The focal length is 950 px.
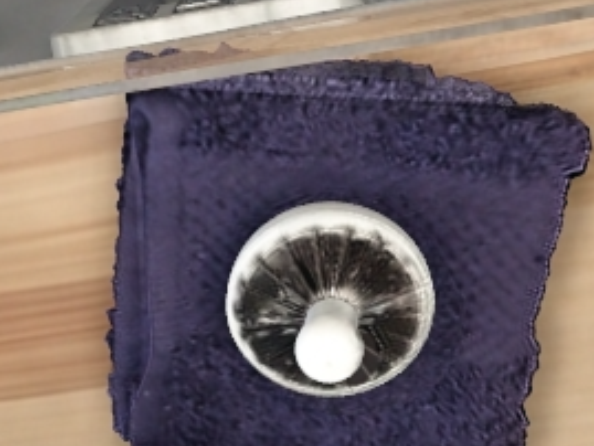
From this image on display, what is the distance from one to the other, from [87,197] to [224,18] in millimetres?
120

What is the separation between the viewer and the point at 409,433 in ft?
0.786

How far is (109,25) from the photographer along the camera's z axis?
32.9 centimetres

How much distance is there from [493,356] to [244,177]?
0.076 meters

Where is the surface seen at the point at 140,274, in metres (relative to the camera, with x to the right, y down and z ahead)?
(-0.037, 0.012, 0.225)

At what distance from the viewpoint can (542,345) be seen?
24.1 centimetres

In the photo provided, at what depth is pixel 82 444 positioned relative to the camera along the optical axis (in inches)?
9.96

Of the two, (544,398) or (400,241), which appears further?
(544,398)

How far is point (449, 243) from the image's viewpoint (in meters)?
0.220

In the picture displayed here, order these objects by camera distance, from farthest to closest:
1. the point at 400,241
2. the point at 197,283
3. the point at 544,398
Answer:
1. the point at 544,398
2. the point at 197,283
3. the point at 400,241

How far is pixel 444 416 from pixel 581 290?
4.6cm

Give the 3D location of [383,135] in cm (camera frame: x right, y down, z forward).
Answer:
(1.9, -1.9, 20.9)

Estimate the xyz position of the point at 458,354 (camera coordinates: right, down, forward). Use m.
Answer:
(0.039, 0.032, 0.231)

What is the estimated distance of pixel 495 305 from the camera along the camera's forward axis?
22.7 cm

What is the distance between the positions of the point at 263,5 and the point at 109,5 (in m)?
0.087

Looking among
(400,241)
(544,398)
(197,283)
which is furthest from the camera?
(544,398)

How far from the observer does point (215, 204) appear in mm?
214

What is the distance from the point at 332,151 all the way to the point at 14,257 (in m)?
0.083

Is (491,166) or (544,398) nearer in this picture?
(491,166)

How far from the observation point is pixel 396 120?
0.207m

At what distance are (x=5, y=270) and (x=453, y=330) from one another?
4.36 inches

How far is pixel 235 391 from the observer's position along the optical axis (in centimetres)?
23.3
